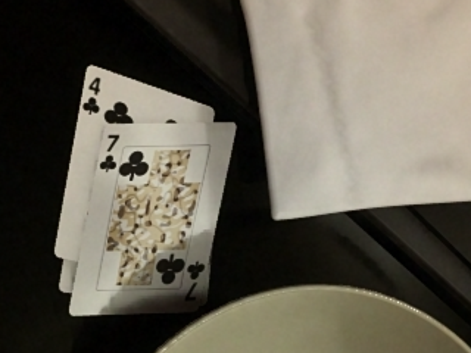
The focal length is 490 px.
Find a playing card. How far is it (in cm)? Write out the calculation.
Location: (149, 224)
Endpoints: (133, 314), (171, 123)
Size in pixels = √((171 - 133)² + (314 - 123)²) = 195 px
Physical size ≈ 8.5 cm
Depth = focal length × physical size / size in pixels = 490 × 8.5 / 195 = 21.4 cm
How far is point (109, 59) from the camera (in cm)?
23.0
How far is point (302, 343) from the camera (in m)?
0.211
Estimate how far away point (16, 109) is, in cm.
22.1
